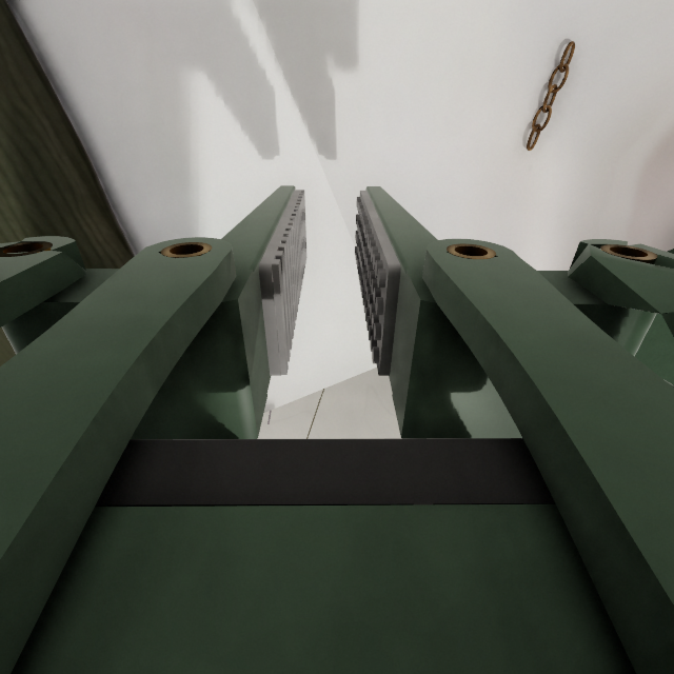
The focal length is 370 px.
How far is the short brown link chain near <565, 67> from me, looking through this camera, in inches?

Close to 5.8in.

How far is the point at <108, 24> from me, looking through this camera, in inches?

Close to 5.6in.

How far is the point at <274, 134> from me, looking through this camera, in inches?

Close to 6.2in.

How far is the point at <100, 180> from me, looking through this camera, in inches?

Close to 6.4in.

